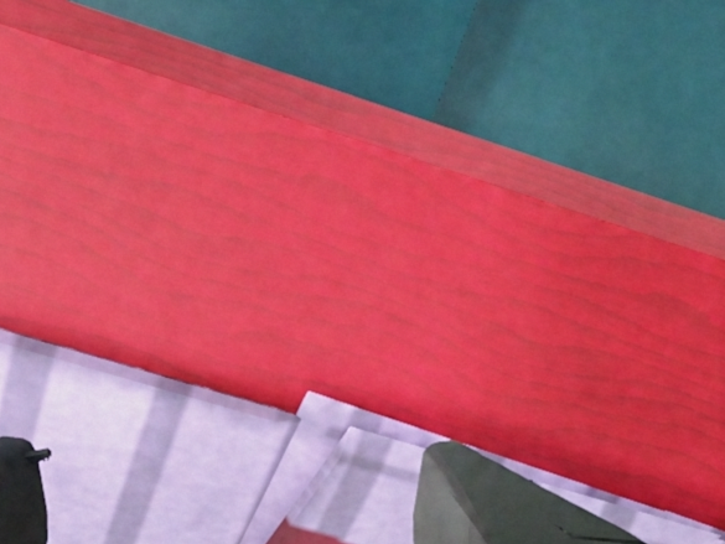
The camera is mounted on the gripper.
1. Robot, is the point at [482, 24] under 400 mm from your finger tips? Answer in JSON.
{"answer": true}
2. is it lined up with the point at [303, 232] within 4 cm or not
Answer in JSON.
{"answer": true}
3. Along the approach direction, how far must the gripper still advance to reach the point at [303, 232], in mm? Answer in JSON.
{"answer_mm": 65}
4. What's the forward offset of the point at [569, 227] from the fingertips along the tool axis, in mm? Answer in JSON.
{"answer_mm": 65}
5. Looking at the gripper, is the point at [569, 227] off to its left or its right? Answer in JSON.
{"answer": "right"}
